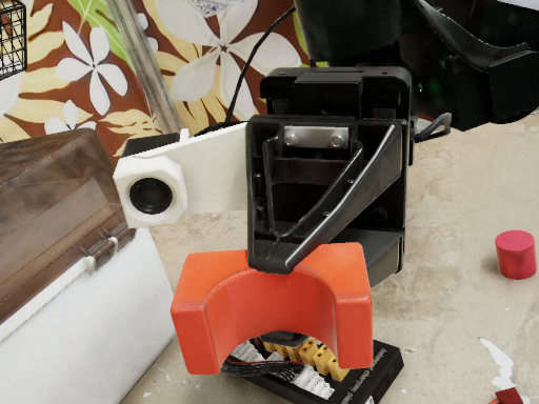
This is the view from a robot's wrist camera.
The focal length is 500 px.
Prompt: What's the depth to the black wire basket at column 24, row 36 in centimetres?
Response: 48.7cm

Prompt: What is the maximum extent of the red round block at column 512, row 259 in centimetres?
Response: 4.1cm

